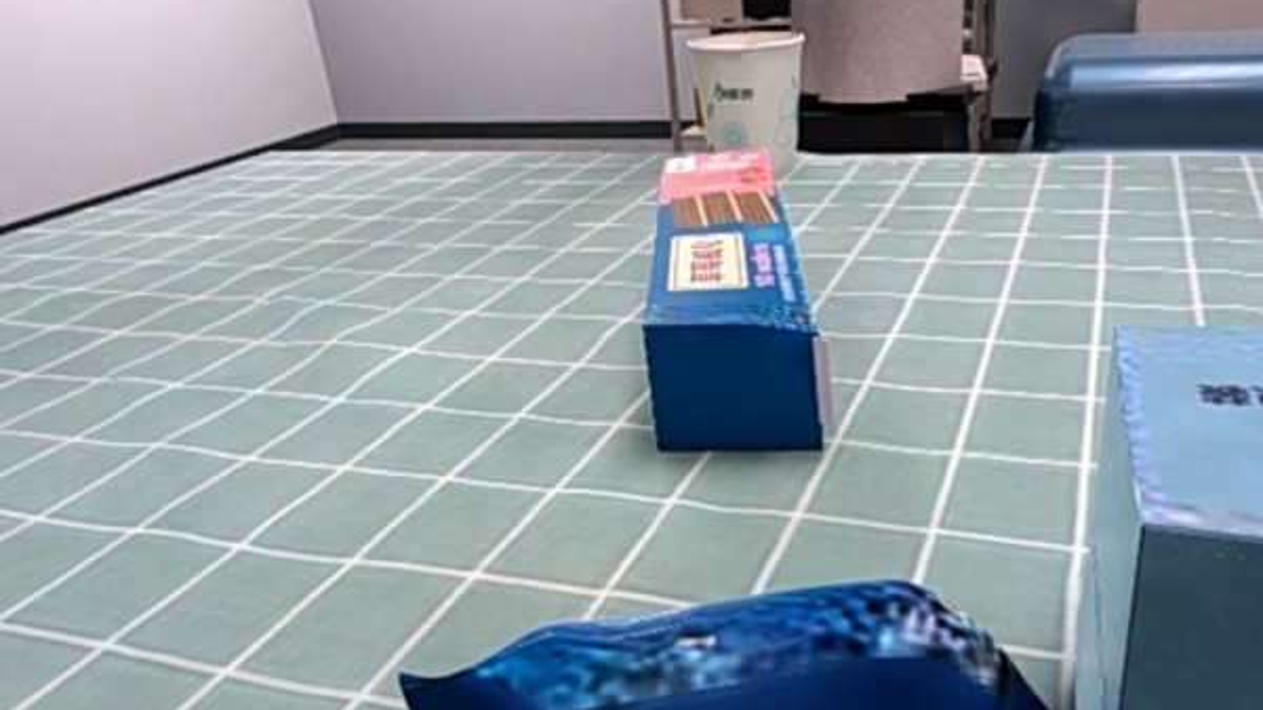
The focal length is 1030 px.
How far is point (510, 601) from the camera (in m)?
0.266
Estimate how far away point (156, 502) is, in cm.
32.5
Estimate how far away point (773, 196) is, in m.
0.432
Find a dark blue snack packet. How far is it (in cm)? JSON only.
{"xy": [651, 706], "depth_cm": 17.3}
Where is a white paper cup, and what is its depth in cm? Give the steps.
Location: (727, 70)
Endpoints: (699, 97), (797, 104)
Apparent span = sqrt((797 - 699)**2 + (104 - 97)**2) = 98 px
Actual span ~ 6.1 cm
Distance = focal length * actual span / apparent span = 1030 * 6.1 / 98 = 64.1 cm
